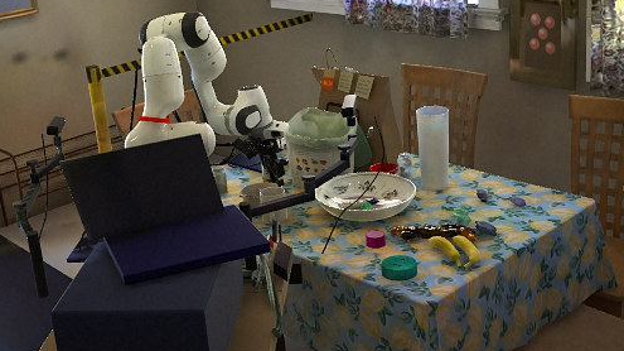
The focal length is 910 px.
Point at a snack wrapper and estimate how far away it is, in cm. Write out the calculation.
Position in the image: (433, 230)
Edges: (391, 231), (476, 233)
Apparent span = √((476 − 391)² + (233 − 231)²) = 85 px
Real span ≈ 25.4 cm
Distance from the camera = focal length × real span ÷ apparent span = 910 × 25.4 ÷ 85 = 271.9 cm
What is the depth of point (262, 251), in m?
2.176
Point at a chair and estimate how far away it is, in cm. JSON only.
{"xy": [470, 86], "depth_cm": 371.8}
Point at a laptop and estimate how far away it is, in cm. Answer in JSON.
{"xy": [164, 198], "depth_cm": 232.1}
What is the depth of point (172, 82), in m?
2.538
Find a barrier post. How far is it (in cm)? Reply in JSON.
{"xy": [98, 111], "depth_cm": 423.8}
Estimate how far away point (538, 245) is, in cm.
271.0
